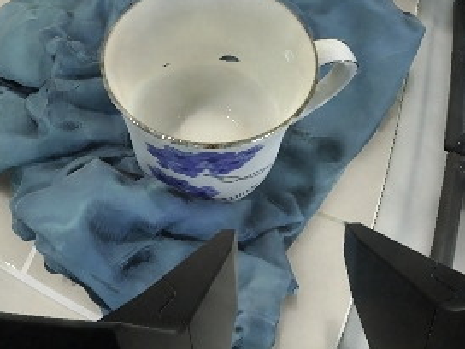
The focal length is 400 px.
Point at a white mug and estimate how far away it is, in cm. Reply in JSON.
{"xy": [245, 112], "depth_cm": 25.1}
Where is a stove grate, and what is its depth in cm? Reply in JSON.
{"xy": [464, 175], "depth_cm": 27.6}
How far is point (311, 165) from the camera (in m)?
0.26
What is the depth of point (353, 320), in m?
0.22
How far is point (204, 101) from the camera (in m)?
0.25
